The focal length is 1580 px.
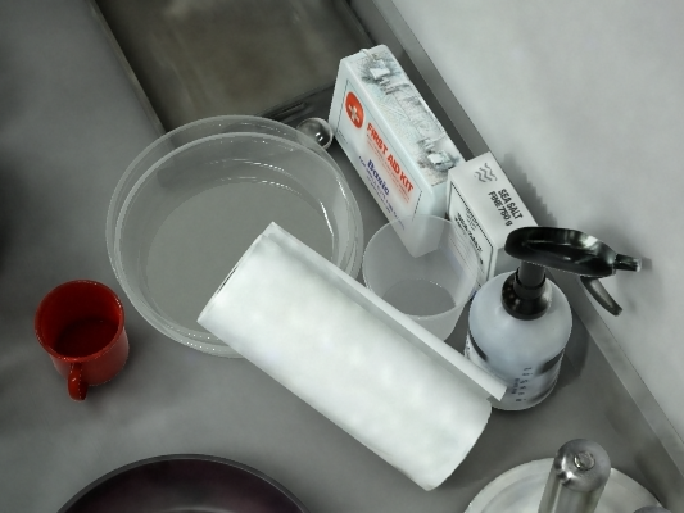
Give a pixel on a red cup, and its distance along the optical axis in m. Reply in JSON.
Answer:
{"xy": [72, 318], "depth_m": 1.662}

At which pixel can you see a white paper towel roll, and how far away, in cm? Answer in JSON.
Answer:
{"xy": [358, 376], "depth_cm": 149.1}

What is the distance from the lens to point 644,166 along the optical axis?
131.4cm

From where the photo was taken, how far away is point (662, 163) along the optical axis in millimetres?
1280

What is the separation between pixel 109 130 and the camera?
178.5 centimetres

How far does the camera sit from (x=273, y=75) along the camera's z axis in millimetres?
1812

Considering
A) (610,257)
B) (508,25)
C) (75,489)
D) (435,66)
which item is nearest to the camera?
(610,257)

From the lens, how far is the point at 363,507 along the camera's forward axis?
1578 mm

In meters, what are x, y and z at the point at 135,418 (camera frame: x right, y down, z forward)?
(-0.212, 0.167, 1.624)

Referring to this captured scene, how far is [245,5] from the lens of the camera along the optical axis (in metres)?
1.86

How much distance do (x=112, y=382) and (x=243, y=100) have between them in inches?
14.47

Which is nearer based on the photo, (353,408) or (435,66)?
(353,408)

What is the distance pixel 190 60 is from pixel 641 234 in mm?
653

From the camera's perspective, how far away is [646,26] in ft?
3.94

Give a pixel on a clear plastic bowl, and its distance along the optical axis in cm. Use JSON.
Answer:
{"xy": [250, 145], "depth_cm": 171.4}

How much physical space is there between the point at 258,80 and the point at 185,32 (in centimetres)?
11.0

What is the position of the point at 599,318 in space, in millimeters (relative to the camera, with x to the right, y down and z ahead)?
(255, 61, 1563)

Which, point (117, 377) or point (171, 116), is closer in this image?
point (117, 377)

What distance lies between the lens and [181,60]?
5.979 ft

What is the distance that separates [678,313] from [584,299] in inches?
7.79
